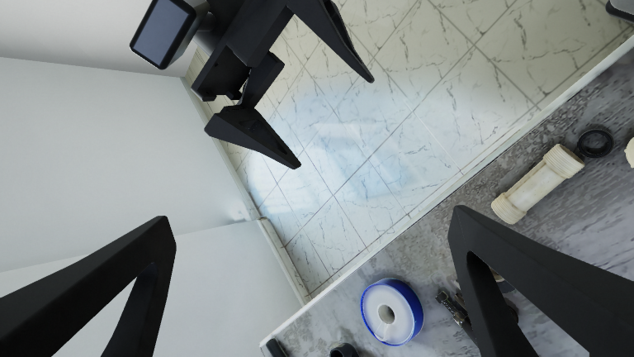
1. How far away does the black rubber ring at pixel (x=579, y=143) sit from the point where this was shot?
34.5 centimeters
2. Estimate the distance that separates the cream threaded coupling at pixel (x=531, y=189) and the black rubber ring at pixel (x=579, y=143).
5.8 centimeters
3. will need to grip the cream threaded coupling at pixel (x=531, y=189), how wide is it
2.6 centimeters
